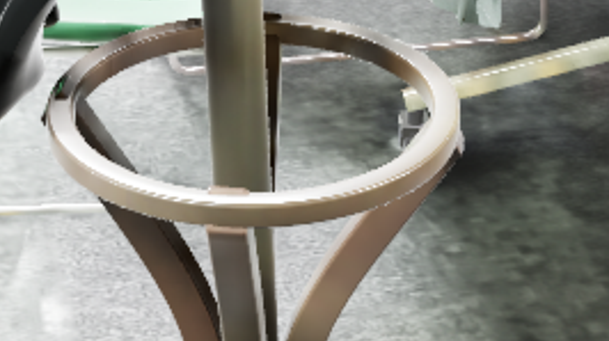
Question: I want to know how far the point at (408, 179) is from the point at (475, 74). Give it in m.
Answer: 1.09 metres

Question: Which lies at a shorter distance from the camera: the point at (346, 259) or the point at (475, 74)?
Answer: The point at (346, 259)

Question: Compute the depth of the point at (209, 30) in camera coordinates. Give it in m.
Answer: 1.56 metres

Question: What is the Euclidean distance between the point at (314, 24) and the point at (209, 30) in m?
Answer: 0.16 metres

Question: Work out how far the point at (314, 24) is from the camera's viewpoint. Give it in m.
Answer: 1.70 metres

